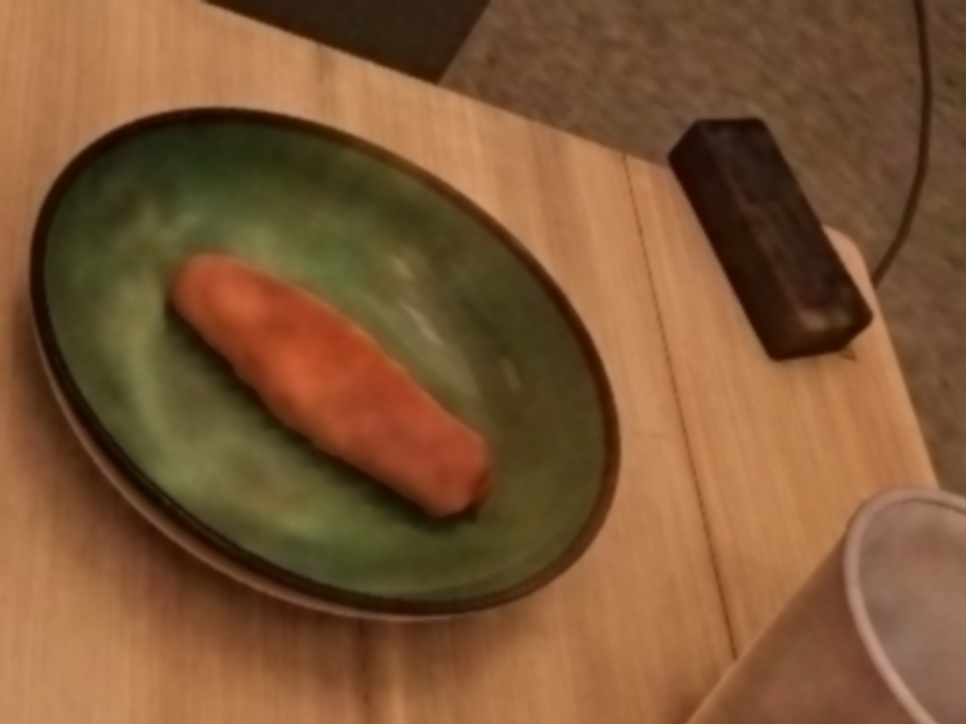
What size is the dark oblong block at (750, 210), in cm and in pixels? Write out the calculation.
Physical size ≈ 12.7 cm
Edge pixels: (698, 119), (830, 352)
Size in pixels = √((830 - 698)² + (352 - 119)²) = 268 px
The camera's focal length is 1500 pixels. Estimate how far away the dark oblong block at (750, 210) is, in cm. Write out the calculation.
Distance = focal length · physical size / size in pixels = 1500 · 12.7 / 268 = 71.1 cm
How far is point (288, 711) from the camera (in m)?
0.464
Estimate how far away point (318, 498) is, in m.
0.504
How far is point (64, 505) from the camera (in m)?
0.470
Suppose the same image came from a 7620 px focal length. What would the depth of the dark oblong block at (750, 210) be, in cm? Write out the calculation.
Distance = focal length · physical size / size in pixels = 7620 · 12.7 / 268 = 361.1 cm
